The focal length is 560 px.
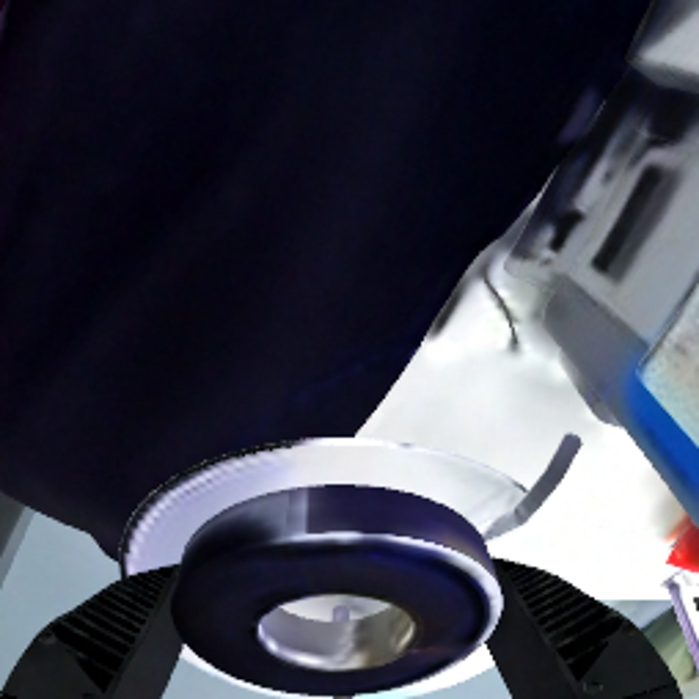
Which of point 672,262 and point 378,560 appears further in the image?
point 672,262

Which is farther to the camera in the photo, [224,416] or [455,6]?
[224,416]

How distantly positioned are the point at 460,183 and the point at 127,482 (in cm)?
23.5

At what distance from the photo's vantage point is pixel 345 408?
11.26 inches

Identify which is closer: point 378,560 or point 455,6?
point 378,560

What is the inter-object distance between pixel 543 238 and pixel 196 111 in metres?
0.17

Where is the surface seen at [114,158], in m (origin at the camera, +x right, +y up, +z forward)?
(-0.097, 0.075, 0.204)

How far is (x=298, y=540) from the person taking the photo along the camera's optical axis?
0.380 ft

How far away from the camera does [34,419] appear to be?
0.854 feet

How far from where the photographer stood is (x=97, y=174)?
0.675 feet

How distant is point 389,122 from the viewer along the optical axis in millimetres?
203

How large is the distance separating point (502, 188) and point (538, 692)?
0.658 ft

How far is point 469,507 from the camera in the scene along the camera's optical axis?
0.657 ft

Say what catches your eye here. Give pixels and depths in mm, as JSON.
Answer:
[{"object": "dark tape roll", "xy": [331, 529], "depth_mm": 117}]

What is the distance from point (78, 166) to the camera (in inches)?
8.00

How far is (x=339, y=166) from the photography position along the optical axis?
21.0cm

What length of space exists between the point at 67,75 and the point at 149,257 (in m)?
0.09

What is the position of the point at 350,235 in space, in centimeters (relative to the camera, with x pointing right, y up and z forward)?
(0.1, 4.8, 23.0)
